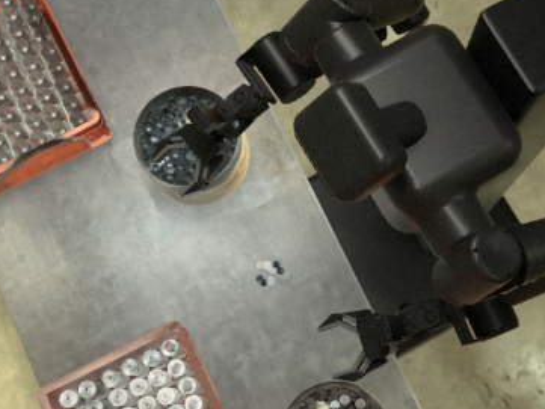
### The spot at pixel (375, 89) vs the dark grey bucket at (360, 390), which is nearer the lens? Tell me briefly.
The spot at pixel (375, 89) is in front.

### Out of the spot at pixel (326, 193) and the spot at pixel (3, 126), which is closer in? Tell me briefly.
The spot at pixel (3, 126) is closer to the camera.

### Check: the spot at pixel (512, 264) nearer than 1.7ft to camera? (Y/N)
N.

### Say the depth of the spot at pixel (503, 166). Tell me briefly.
Maybe 4.0ft.

### How far from the camera would you say the spot at pixel (65, 56) is? Tell me briefly.
That's 5.9ft.

### camera to the spot at pixel (501, 243) distance pls
Tell me briefly.
3.9ft, roughly.

